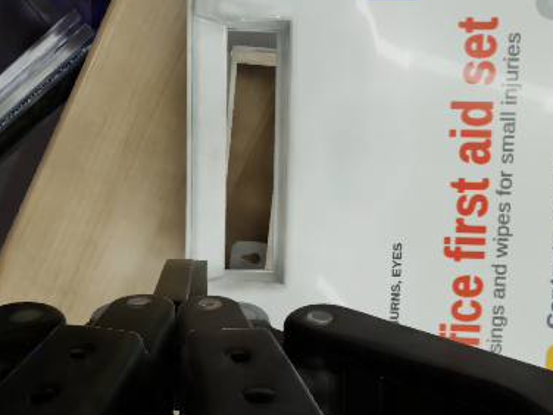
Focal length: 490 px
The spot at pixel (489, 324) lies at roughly 215 millimetres from the camera.
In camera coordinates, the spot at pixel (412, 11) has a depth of 193 millimetres.
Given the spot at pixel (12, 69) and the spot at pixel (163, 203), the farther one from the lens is the spot at pixel (12, 69).
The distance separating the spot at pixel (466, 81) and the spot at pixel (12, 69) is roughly 296 millimetres.
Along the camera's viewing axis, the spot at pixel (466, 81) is 199 millimetres out.
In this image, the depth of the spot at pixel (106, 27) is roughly 247 millimetres.
